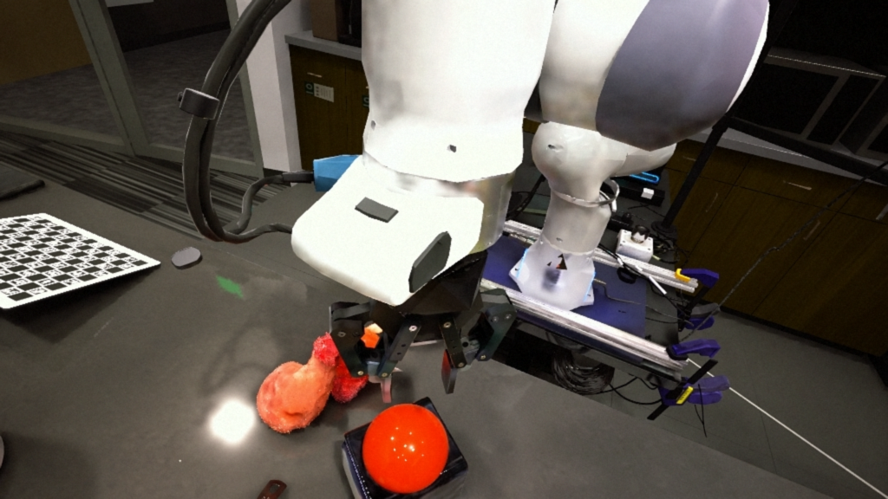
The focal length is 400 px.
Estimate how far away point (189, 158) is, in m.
0.16
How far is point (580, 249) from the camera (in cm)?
74.9
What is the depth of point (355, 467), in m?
0.42
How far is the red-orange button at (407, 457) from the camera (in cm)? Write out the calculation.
Physical size: about 12.1 cm
Opposite edges: (347, 479), (455, 441)
Size in the image = sqrt((455 - 347)^2 + (479 - 441)^2) = 114 px
Distance from the camera = focal length * physical size / size in the image = 400 * 12.1 / 114 = 42.5 cm
